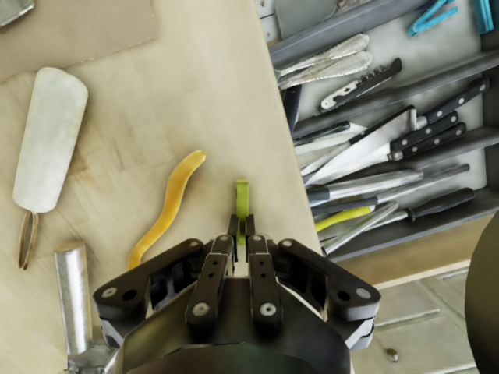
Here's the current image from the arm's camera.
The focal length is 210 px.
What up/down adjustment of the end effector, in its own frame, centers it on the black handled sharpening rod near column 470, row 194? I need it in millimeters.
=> Down by 32 mm.
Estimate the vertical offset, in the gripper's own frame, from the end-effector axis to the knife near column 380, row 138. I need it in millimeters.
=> Up by 57 mm.
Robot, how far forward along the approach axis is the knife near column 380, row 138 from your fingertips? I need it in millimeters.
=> 170 mm.
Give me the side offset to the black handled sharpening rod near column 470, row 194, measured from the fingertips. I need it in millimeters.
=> Right by 366 mm.
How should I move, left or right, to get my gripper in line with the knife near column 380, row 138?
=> Right.
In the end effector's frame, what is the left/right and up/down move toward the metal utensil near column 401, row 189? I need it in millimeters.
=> Right by 248 mm and down by 22 mm.
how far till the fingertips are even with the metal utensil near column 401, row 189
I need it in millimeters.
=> 159 mm.
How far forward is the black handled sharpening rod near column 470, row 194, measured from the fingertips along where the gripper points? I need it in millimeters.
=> 164 mm.
